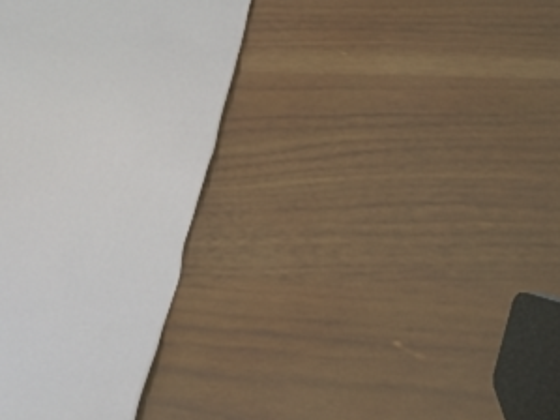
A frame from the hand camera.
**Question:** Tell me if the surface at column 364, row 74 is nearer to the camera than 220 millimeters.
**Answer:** no

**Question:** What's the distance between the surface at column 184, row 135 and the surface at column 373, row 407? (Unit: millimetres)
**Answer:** about 130 millimeters

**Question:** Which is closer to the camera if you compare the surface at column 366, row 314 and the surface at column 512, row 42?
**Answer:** the surface at column 366, row 314

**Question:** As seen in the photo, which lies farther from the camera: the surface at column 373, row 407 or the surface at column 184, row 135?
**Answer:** the surface at column 184, row 135

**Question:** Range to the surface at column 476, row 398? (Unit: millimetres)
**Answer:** about 235 millimeters

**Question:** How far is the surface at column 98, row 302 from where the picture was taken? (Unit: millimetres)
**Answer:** about 234 millimeters

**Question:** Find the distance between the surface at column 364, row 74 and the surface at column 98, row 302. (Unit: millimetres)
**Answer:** about 159 millimeters

